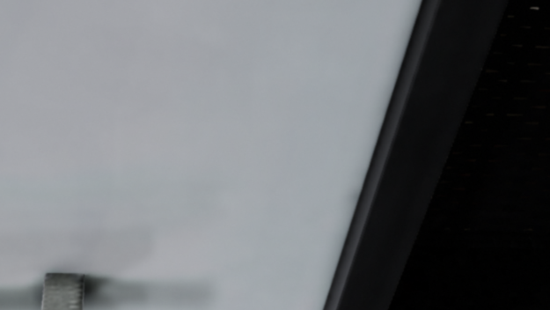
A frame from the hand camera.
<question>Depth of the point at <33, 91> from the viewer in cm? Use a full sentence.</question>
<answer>From the viewpoint of this photo, the point at <33, 91> is 24.1 cm away.</answer>
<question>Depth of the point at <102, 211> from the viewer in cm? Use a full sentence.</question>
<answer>From the viewpoint of this photo, the point at <102, 211> is 27.4 cm away.</answer>
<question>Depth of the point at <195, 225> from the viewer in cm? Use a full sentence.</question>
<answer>From the viewpoint of this photo, the point at <195, 225> is 28.2 cm away.</answer>
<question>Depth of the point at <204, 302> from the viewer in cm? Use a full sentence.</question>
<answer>From the viewpoint of this photo, the point at <204, 302> is 30.8 cm away.</answer>
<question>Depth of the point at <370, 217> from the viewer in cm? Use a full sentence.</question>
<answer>From the viewpoint of this photo, the point at <370, 217> is 27.7 cm away.</answer>
